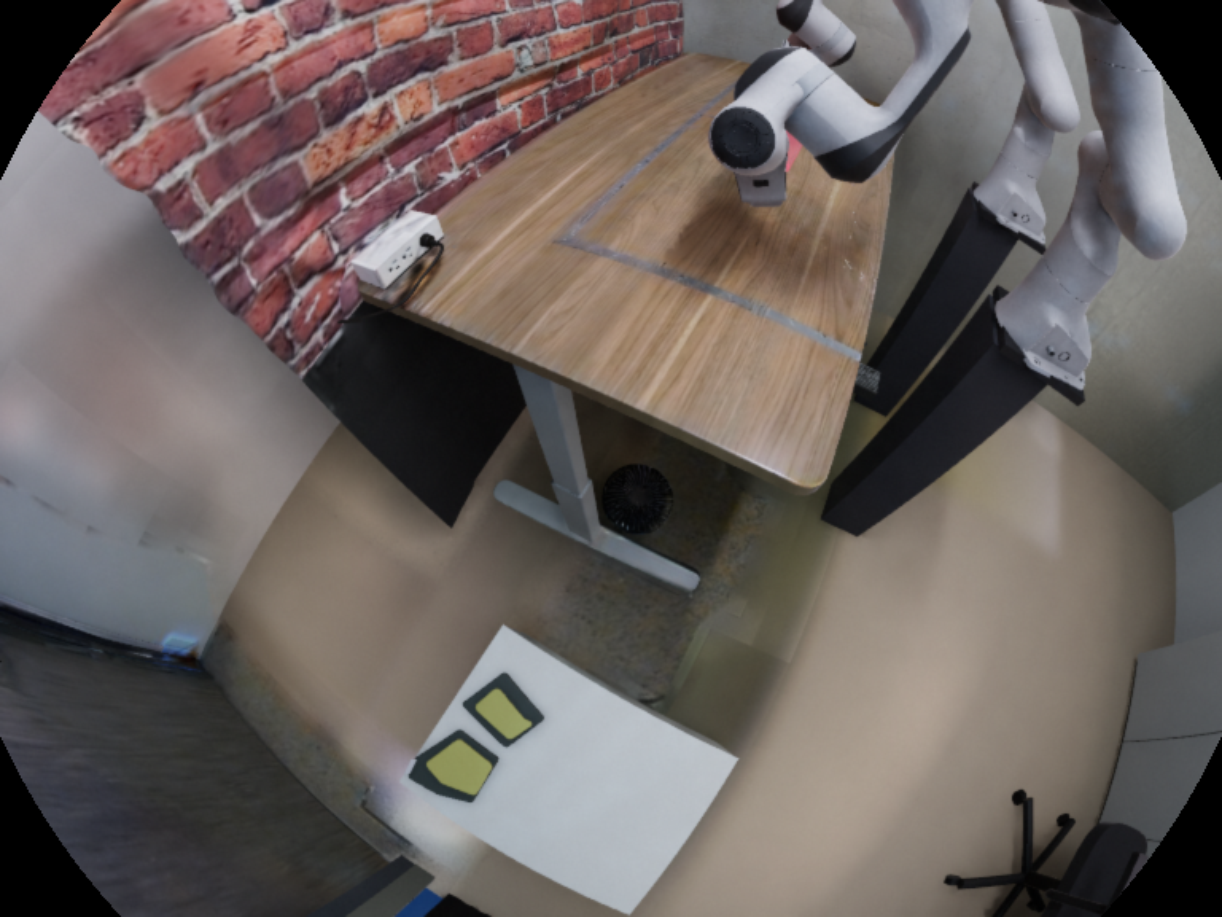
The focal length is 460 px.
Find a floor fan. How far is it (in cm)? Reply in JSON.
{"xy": [645, 503], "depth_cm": 129.3}
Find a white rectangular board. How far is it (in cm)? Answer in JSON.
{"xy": [516, 757], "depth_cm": 86.4}
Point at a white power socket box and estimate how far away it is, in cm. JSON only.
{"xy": [396, 249], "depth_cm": 59.8}
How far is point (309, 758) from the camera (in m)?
1.023
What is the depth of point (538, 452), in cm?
146.8
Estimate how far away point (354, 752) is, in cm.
104.7
